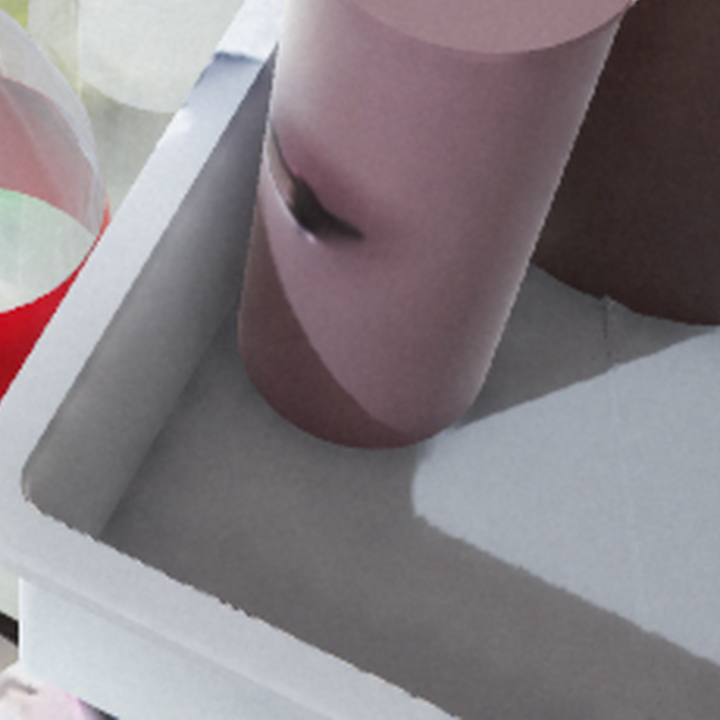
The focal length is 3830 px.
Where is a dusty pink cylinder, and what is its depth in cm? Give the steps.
Position in the image: (411, 161)
Endpoints: (272, 88), (578, 126)
Size in pixels = √((578 − 272)² + (126 − 88)²) = 308 px
Real size ≈ 9.3 cm
Depth = focal length × real size / size in pixels = 3830 × 9.3 / 308 = 115.6 cm
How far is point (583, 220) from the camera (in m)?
1.279
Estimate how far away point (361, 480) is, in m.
1.265
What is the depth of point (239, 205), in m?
1.258
